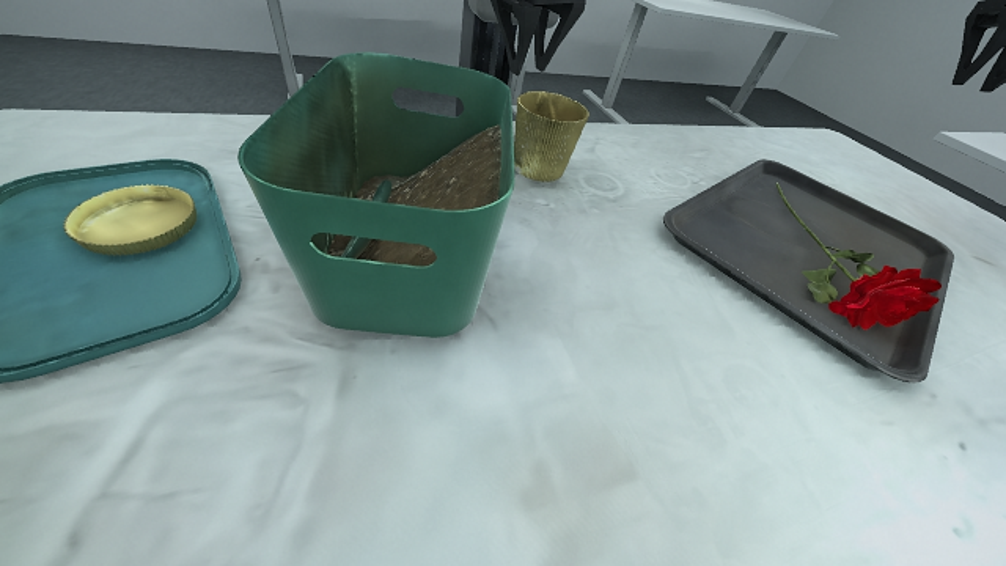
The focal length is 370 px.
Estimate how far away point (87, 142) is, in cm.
42.6
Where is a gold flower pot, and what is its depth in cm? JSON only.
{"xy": [543, 132], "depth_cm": 47.1}
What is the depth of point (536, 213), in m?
0.48
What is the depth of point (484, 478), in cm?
25.0
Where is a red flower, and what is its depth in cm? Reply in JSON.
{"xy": [907, 299], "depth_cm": 38.6}
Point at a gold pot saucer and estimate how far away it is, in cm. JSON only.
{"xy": [115, 220], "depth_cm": 34.5}
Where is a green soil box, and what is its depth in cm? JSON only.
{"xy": [348, 142], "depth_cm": 38.5}
